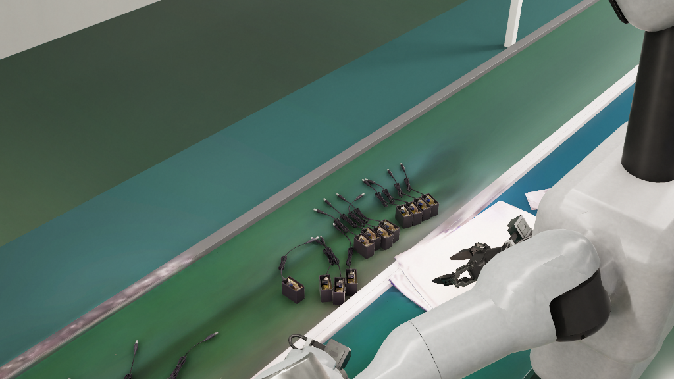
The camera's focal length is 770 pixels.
1. What distance is the white rail at column 582, row 117 from the camera at? Use a full sentence.
From where the picture was taken, the white rail at column 582, row 117 is about 237 centimetres away.
2. Find the real distance, not the image one, between point column 488, row 56 and point column 362, row 358. Use a full sentence.
A straight line from point column 488, row 56 to point column 362, row 358 would be 146 centimetres long.
3. Where along the depth axis is the adapter at column 362, row 245, counting from the camera? Use a full sentence.
From the viewpoint of this photo, the adapter at column 362, row 245 is 185 centimetres away.
4. depth from camera for point column 362, row 358
Use a full sentence.
The image puts point column 362, row 358 at a depth of 161 centimetres.
5. Okay, how far behind point column 341, row 252 does point column 488, row 56 sit? Use a full sentence.
The depth gap between point column 341, row 252 and the farther point column 488, row 56 is 84 centimetres.
6. Give me the range from the camera to point column 316, row 349. Use a full sentence.
In camera coordinates, point column 316, row 349 has a depth of 125 centimetres.
7. At what distance from the camera does point column 343, row 115 appear? Use a full sentence.
The camera sees point column 343, row 115 at a depth of 239 centimetres.
